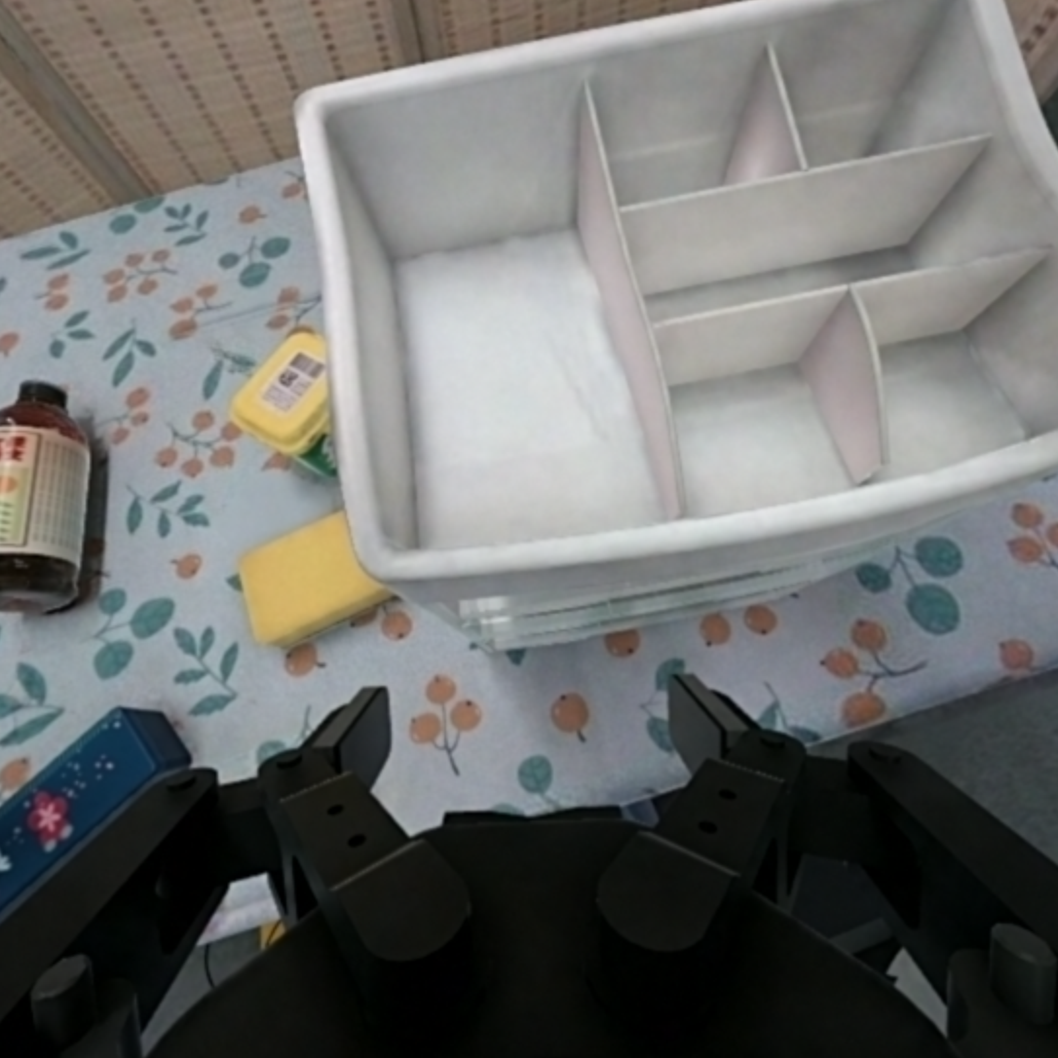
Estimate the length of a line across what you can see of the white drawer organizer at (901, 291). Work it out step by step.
Actual span ≈ 23.3 cm
Edge pixels: (667, 15), (784, 598)
Span in pixels = √((784 - 667)² + (598 - 15)²) = 595 px
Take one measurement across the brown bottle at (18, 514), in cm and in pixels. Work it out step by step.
Actual span ≈ 17.6 cm
Edge pixels: (9, 611), (30, 395)
Span in pixels = √((30 - 9)² + (611 - 395)²) = 217 px
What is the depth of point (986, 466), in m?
0.121
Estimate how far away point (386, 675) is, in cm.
32.8
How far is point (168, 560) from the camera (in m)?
0.371
